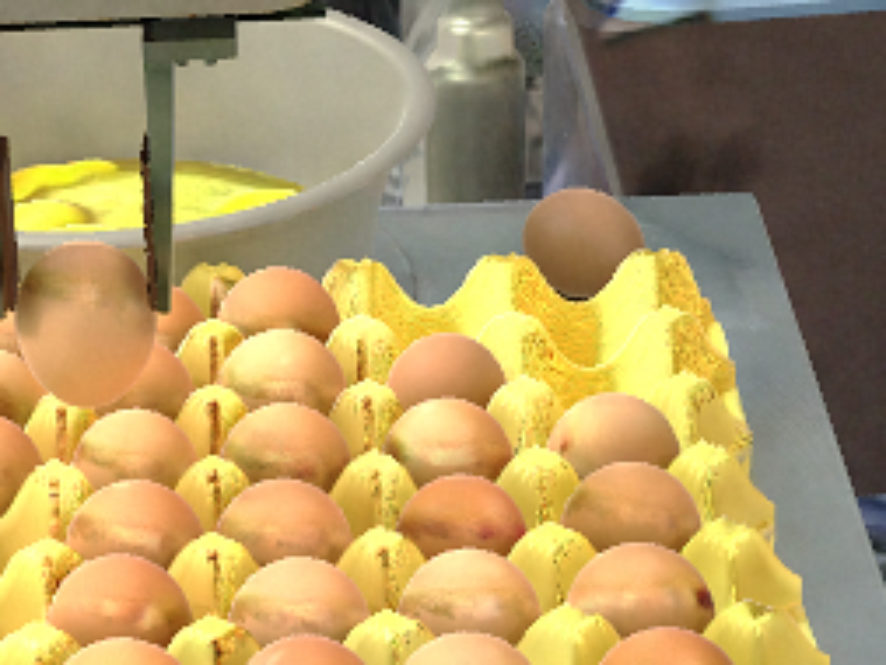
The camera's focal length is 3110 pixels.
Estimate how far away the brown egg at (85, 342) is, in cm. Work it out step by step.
Real size ≈ 5.1 cm
Opposite edges: (85, 242), (85, 409)
Apparent size = 409 - 242 = 167 px
Depth = focal length × real size / apparent size = 3110 × 5.1 / 167 = 95.0 cm
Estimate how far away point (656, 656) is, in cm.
85.0
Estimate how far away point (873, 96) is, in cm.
243.6
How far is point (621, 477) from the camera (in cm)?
93.8
